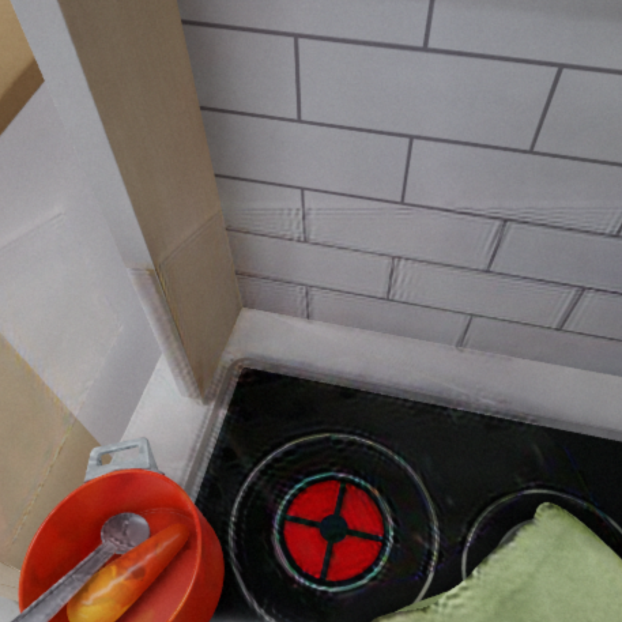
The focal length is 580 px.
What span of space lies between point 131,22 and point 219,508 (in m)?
0.222

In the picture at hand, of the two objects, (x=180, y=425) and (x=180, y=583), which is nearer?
(x=180, y=583)

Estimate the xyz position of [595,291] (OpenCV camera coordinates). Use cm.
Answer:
(14.7, -0.9, 30.2)

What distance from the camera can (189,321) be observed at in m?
0.304

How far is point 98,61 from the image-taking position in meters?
0.189

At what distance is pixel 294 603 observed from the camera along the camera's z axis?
271 mm

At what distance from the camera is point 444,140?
0.254m

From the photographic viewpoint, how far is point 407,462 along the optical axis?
0.313 m

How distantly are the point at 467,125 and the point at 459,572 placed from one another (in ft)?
0.681

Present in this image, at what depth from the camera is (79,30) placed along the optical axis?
0.177 metres

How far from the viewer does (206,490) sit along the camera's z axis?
305 mm

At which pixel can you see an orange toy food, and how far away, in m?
[87,607], 0.251 m

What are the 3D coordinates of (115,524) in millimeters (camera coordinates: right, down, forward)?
(-99, 109, 288)

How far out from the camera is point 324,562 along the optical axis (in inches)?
11.10

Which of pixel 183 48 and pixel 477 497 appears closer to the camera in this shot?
pixel 183 48

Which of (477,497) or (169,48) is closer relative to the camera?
(169,48)

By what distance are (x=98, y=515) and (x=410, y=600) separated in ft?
0.526

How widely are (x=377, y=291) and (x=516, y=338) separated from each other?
8.8 cm
